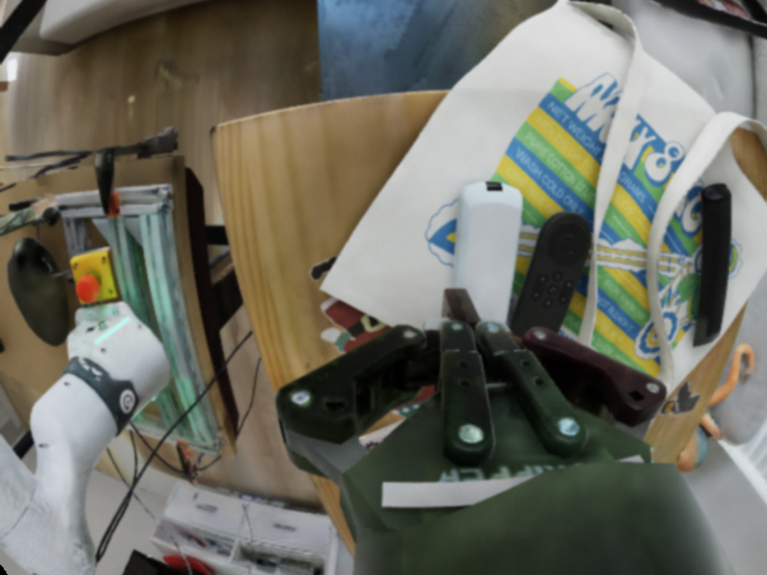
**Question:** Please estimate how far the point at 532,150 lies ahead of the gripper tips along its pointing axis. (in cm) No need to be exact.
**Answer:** ~5 cm

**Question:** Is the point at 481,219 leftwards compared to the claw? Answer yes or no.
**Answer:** No

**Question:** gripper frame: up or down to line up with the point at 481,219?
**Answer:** Up

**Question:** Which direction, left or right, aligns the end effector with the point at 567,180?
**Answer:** Right

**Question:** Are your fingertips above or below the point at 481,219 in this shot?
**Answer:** Below

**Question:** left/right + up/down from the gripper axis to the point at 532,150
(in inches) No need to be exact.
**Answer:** 2 in right; 3 in up

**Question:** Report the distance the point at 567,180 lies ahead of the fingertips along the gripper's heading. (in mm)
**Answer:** ~54 mm

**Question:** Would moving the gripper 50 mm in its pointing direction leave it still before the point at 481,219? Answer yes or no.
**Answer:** No

